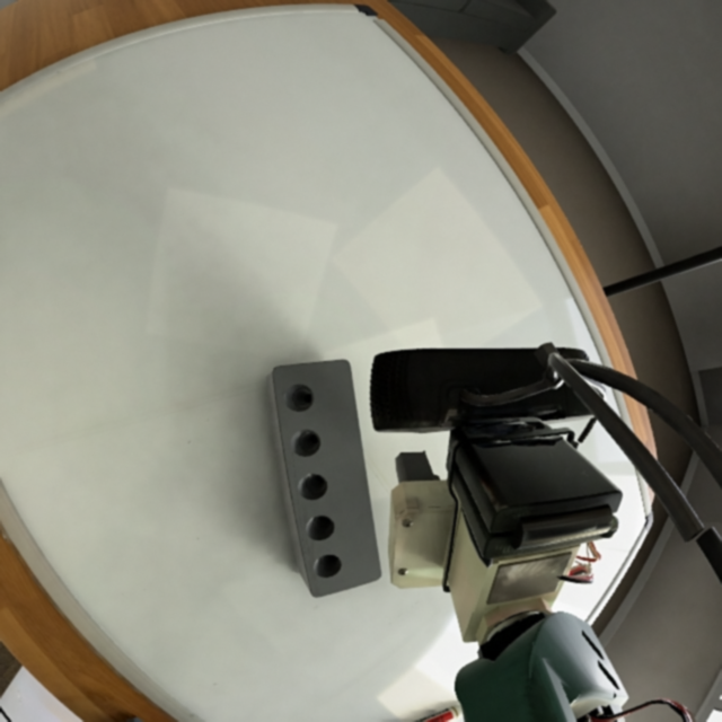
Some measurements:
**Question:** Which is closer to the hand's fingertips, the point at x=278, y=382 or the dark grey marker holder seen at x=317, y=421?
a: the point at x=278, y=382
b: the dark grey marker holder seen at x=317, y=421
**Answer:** b

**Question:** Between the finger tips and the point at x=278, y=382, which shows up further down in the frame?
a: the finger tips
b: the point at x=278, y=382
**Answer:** a

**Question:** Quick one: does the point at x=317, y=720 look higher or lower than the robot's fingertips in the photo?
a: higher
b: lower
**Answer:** b

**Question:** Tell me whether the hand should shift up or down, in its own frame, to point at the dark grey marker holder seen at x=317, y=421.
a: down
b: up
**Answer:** b

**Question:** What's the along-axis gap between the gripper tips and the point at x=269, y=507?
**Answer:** 19 mm.

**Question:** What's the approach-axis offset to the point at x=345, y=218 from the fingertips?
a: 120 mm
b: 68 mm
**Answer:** a

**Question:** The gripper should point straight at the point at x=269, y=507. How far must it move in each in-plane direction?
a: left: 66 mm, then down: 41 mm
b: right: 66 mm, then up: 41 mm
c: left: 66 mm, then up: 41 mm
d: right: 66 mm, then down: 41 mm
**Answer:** a

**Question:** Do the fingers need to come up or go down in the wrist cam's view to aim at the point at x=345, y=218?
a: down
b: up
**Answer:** b

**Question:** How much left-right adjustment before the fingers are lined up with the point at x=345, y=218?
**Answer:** Left: 18 mm.

